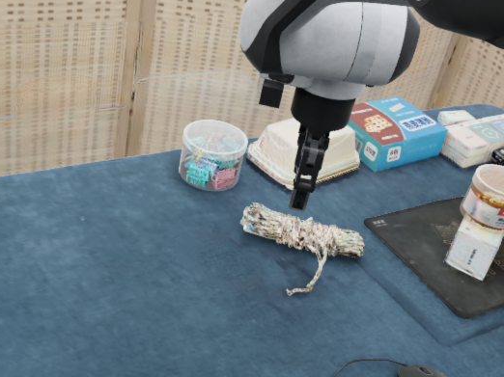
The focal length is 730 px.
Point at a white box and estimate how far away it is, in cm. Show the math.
Position in the image: (484, 247)
Edge pixels: (463, 271), (482, 229)
Span in pixels = √((482 - 463)² + (271 - 229)²) = 46 px
Physical span ≈ 6.7 cm
Depth = focal length × physical span / span in pixels = 730 × 6.7 / 46 = 106.3 cm
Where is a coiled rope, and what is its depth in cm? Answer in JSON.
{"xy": [298, 228], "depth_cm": 102.8}
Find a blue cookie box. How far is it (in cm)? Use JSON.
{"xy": [378, 127], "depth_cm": 127.0}
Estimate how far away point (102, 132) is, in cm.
177.5
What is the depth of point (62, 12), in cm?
155.2
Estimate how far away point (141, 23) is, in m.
1.637
